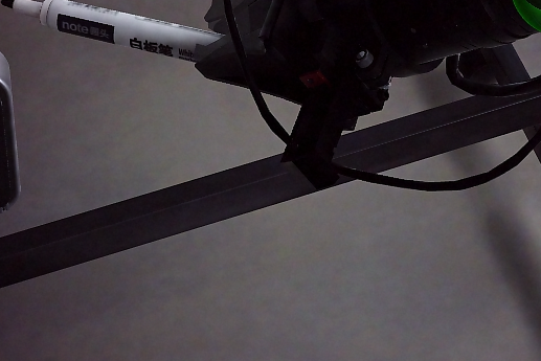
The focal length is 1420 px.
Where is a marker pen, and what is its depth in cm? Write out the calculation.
Location: (85, 20)
Edge pixels: (107, 42), (114, 10)
Apparent size = √((114 − 107)² + (42 − 10)²) = 33 px
Physical size ≈ 1.5 cm
Depth = focal length × physical size ÷ apparent size = 1420 × 1.5 ÷ 33 = 64.5 cm
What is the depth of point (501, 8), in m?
0.529
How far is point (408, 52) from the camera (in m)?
0.565
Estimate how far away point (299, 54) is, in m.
0.573
